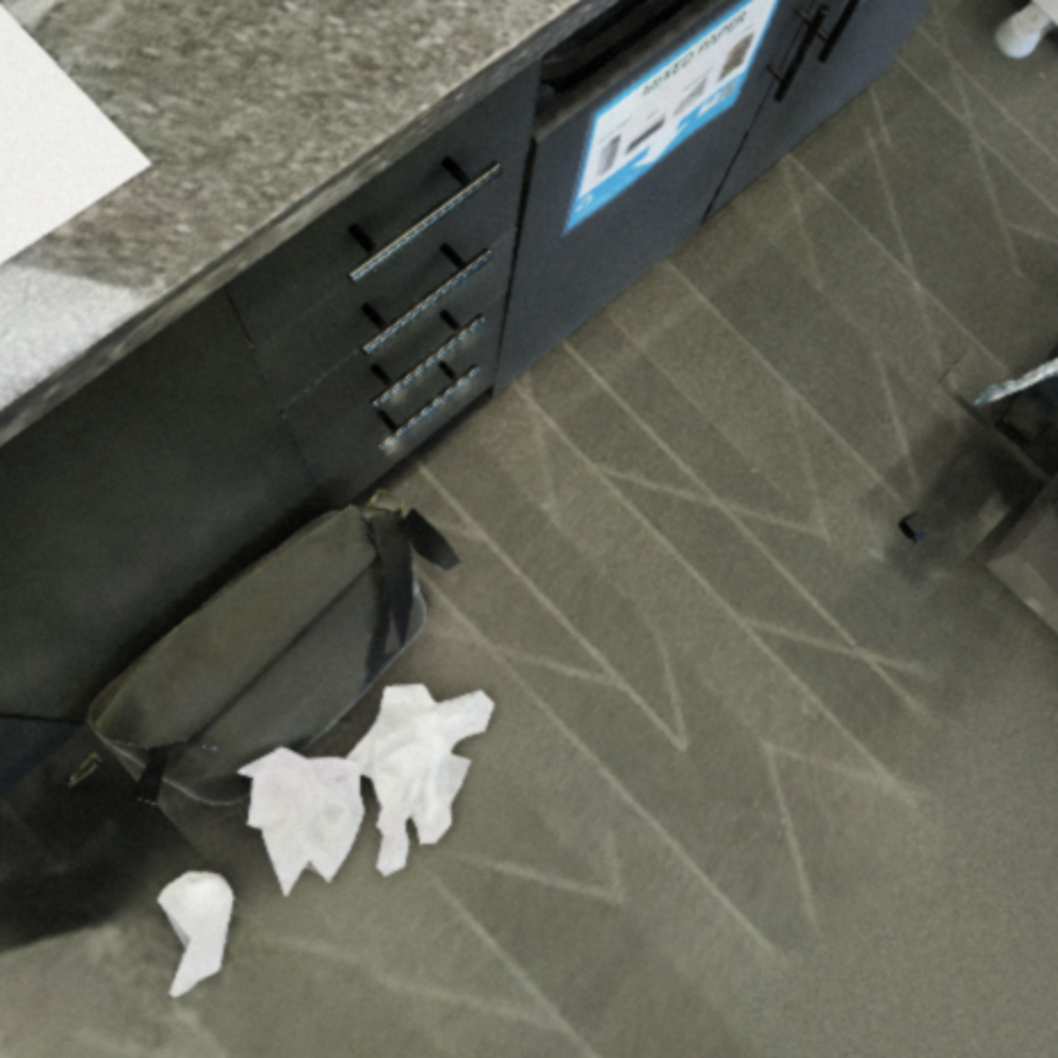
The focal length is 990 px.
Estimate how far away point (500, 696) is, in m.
1.44
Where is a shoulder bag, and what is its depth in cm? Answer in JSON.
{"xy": [297, 664], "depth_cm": 125.8}
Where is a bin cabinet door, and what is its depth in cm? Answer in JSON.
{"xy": [660, 176], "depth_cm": 124.4}
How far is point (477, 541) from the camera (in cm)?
149.0
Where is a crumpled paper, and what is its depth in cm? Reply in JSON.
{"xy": [197, 904], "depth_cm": 128.0}
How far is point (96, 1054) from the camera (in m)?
1.27
